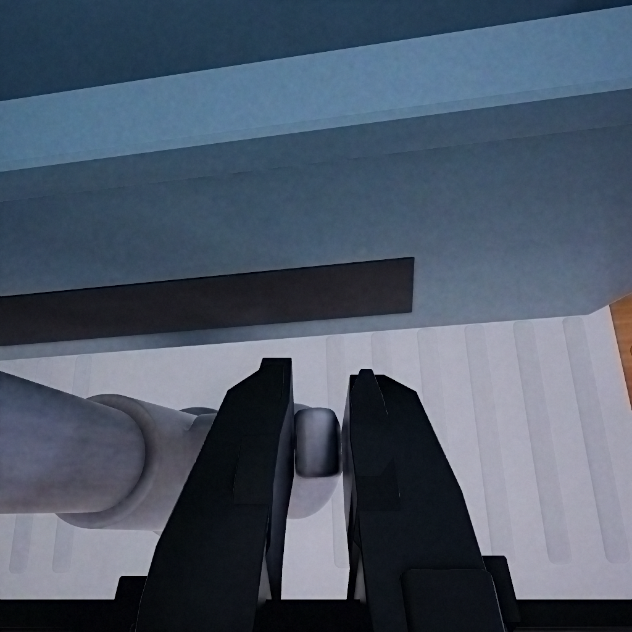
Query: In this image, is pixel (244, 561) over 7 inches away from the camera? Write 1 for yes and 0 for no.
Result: 0
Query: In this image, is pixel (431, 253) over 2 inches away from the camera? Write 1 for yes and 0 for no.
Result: 1
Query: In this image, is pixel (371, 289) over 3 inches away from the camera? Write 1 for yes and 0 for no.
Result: 1
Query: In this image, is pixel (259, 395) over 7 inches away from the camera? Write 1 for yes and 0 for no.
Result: 0
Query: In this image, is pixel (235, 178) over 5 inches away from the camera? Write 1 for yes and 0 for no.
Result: 0
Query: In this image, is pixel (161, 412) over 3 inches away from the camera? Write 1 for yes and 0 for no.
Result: 1
